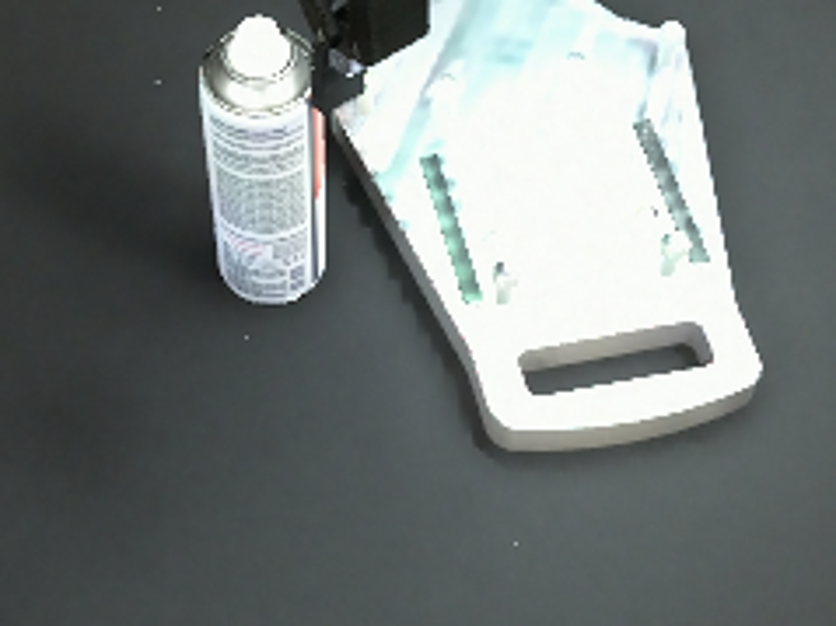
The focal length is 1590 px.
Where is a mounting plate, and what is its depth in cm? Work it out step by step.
Pixel: (459, 152)
Edges: (399, 247), (709, 176)
Apparent span = sqrt((709 - 399)^2 + (247 - 176)^2) = 318 px
True span: about 15.9 cm
Distance = focal length * true span / apparent span = 1590 * 15.9 / 318 = 79.5 cm
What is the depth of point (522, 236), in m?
0.771
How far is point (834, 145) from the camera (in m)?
0.823
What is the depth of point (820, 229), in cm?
79.3
